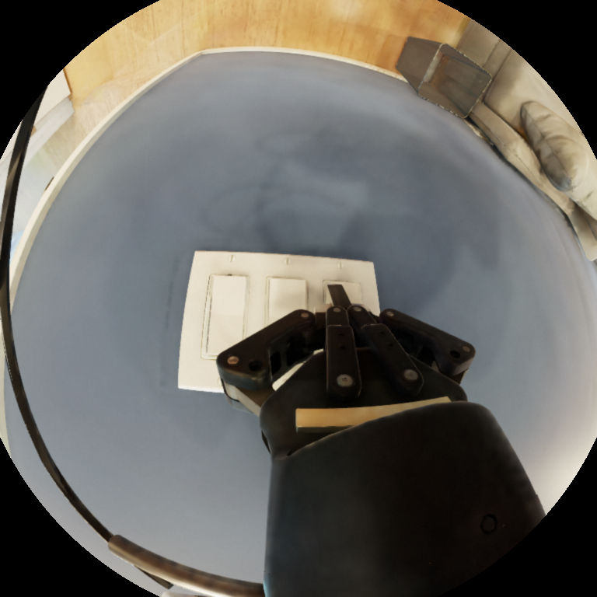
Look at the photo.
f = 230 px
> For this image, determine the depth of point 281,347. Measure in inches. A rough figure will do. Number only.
4
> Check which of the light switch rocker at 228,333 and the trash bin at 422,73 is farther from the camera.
trash bin
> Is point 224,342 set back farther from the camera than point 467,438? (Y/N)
Y
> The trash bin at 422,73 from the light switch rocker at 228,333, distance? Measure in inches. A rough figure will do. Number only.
39
